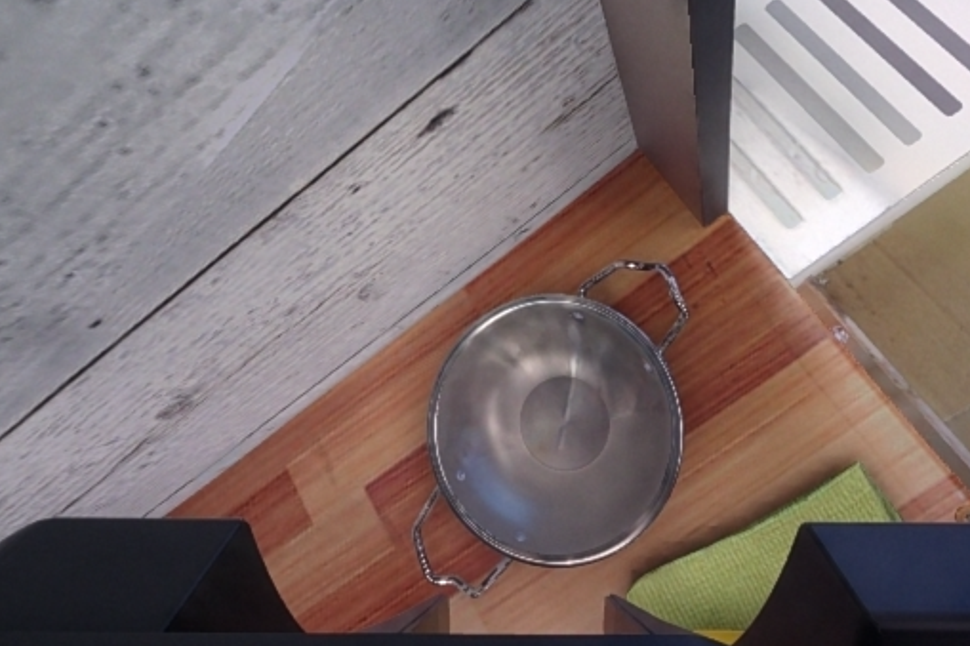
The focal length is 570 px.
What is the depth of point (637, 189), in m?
0.247
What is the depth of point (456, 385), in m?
0.232
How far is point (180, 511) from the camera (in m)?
0.281
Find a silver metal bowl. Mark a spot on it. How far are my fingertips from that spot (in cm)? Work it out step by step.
Where the fingertips would meet: at (526, 608), depth ≈ 14.6 cm
Silver metal bowl: at (551, 473), depth ≈ 23.5 cm
Forward = object depth - fingertip depth = 23.5 - 14.6 = 8.9 cm
Right of the fingertips ≈ 0.9 cm
Down from the fingertips ≈ -0.5 cm
Total distance = √(forward² + right² + down²) = √(8.9² + 0.9² + (-0.5)²) = 9.0 cm
